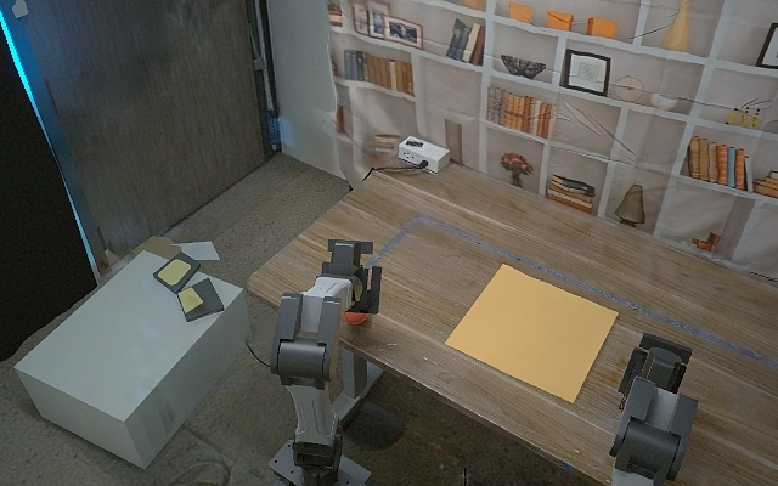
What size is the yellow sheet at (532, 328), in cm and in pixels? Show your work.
Actual size: about 30.0 cm
Edges: (475, 301), (595, 359)
Apparent size = sqrt((595 - 475)^2 + (359 - 301)^2) = 133 px
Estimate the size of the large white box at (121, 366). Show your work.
Actual size: about 67.9 cm
Edges: (69, 430), (200, 272)
Apparent size = sqrt((200 - 69)^2 + (430 - 272)^2) = 205 px
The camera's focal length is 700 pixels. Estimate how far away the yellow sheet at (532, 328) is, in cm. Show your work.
Distance = focal length * actual size / apparent size = 700 * 30.0 / 133 = 157.9 cm
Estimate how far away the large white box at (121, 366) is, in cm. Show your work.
Distance = focal length * actual size / apparent size = 700 * 67.9 / 205 = 231.9 cm
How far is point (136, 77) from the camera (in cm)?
270.8
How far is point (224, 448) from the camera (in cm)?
233.4
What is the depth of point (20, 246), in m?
2.480
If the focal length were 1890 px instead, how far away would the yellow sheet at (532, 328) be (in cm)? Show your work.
Distance = focal length * actual size / apparent size = 1890 * 30.0 / 133 = 426.3 cm
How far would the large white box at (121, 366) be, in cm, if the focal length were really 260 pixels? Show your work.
Distance = focal length * actual size / apparent size = 260 * 67.9 / 205 = 86.1 cm
